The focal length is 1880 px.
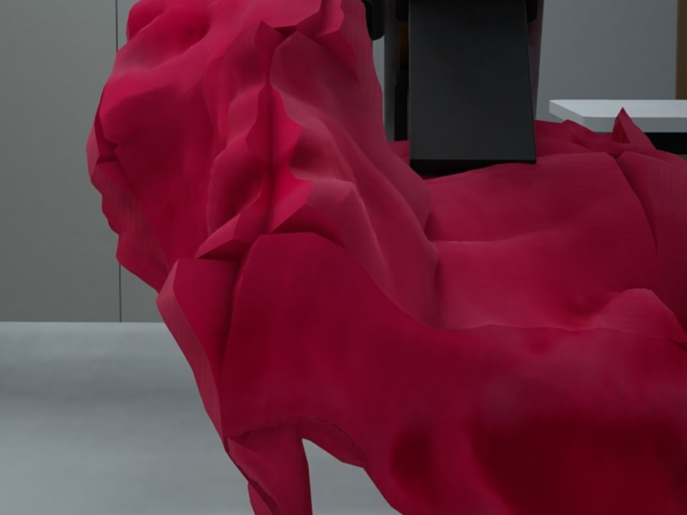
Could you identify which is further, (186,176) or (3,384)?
(3,384)

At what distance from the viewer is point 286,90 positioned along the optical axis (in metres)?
0.401

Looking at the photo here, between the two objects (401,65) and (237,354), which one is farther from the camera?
(401,65)

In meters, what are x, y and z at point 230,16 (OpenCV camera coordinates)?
(-0.026, -0.055, 0.430)

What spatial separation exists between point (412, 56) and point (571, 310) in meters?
0.095

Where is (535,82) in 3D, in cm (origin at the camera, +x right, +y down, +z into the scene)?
(5.4, -4.9, 53.2)

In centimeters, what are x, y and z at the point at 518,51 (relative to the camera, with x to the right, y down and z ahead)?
(4.4, -5.2, 47.9)

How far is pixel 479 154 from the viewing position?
17.78 inches

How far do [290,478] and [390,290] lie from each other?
0.046 m

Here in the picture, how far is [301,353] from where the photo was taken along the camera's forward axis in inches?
14.37

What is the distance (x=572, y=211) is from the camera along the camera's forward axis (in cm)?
44.0

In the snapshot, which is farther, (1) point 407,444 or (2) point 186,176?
(2) point 186,176

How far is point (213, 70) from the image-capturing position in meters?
0.416

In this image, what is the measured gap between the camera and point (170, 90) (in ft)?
1.417

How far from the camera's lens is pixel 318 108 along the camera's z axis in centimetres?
40.4

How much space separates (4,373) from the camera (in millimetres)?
756

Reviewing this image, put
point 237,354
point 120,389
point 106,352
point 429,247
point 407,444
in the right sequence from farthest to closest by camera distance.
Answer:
1. point 106,352
2. point 120,389
3. point 429,247
4. point 407,444
5. point 237,354

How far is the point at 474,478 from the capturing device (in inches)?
15.38

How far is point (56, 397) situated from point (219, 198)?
0.335 metres

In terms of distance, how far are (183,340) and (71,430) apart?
28.8 cm

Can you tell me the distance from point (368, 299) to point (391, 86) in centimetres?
16.7

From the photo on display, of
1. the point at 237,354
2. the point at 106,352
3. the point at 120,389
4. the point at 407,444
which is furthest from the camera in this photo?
the point at 106,352

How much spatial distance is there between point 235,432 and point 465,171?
4.64 inches
